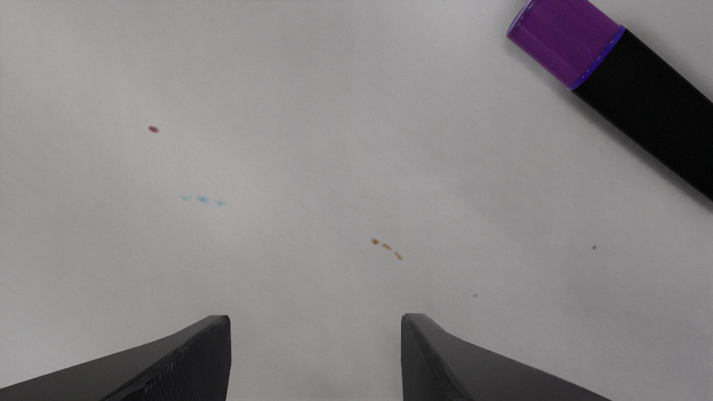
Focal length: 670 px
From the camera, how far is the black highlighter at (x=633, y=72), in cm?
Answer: 22.6 cm
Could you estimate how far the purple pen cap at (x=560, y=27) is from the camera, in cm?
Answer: 22.6 cm
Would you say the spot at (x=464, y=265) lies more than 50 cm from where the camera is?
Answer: no
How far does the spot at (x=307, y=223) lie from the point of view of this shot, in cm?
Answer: 25.2 cm
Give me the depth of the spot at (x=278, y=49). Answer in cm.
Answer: 24.6 cm
